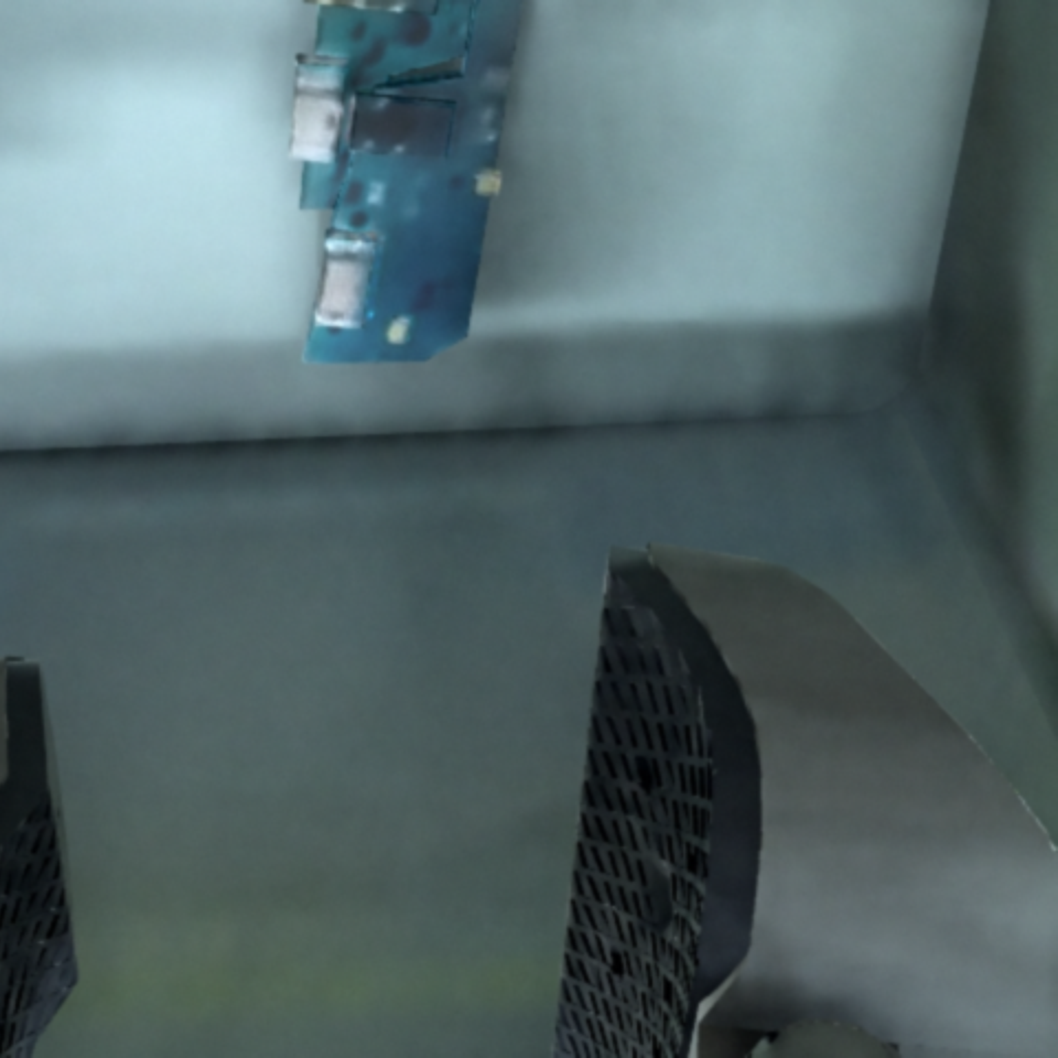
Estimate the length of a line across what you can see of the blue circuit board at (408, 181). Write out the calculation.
Real size ≈ 2.1 cm
Endpoints: (302, 173), (499, 188)
Size in the image = √((499 − 302)² + (188 − 173)²) = 198 px
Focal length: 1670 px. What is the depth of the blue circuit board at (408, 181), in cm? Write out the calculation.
Distance = focal length × real size ÷ size in the image = 1670 × 2.1 ÷ 198 = 17.7 cm
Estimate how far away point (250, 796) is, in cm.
16.4
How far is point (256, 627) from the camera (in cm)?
18.1
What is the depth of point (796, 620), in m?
0.093
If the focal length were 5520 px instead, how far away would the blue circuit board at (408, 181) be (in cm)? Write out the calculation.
Distance = focal length × real size ÷ size in the image = 5520 × 2.1 ÷ 198 = 58.5 cm
